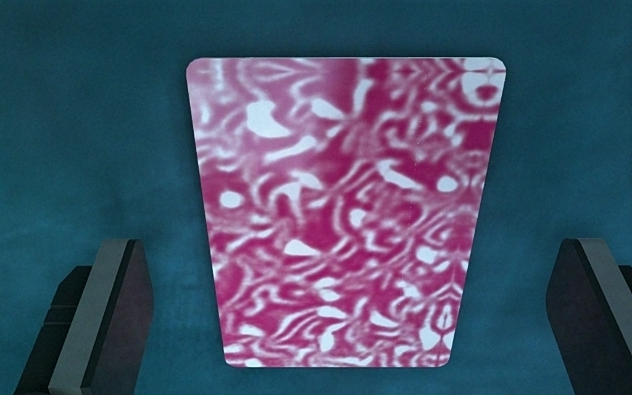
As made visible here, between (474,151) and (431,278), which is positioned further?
(431,278)

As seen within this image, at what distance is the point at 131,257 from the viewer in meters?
0.127

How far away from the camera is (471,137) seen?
0.127 metres

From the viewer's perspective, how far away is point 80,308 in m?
0.117

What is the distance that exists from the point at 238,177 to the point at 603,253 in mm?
72

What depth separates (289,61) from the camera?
0.384ft

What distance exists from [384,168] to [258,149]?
25 millimetres

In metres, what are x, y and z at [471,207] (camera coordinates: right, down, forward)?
(0.032, 0.002, 0.138)

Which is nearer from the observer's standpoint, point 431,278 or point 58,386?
point 58,386

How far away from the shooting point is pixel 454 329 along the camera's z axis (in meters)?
0.162

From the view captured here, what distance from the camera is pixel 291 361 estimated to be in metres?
0.170

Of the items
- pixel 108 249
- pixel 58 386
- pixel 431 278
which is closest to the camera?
pixel 58 386

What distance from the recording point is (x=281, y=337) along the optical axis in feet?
0.537

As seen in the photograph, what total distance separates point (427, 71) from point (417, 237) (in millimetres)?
40

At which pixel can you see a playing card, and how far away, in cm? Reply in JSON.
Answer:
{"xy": [349, 269], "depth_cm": 14.9}

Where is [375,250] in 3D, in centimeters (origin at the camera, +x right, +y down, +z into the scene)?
(1.3, 1.2, 14.6)

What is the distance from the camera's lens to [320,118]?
0.408 feet

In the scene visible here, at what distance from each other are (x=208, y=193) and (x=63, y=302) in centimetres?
3.4
